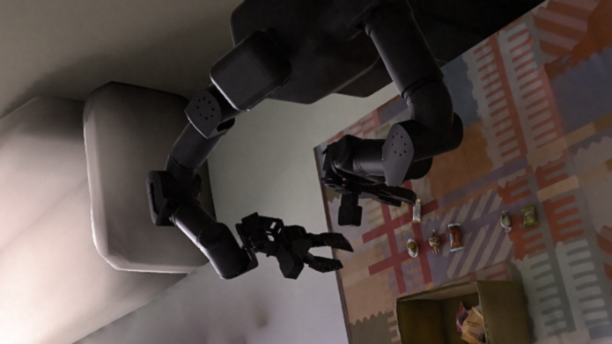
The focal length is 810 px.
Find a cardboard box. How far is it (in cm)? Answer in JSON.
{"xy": [434, 325], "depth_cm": 188.9}
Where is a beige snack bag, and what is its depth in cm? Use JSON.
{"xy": [475, 333], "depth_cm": 176.8}
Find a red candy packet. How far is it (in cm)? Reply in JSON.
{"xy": [456, 239], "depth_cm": 188.7}
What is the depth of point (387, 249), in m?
2.077
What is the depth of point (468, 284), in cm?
168.7
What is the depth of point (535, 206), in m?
1.745
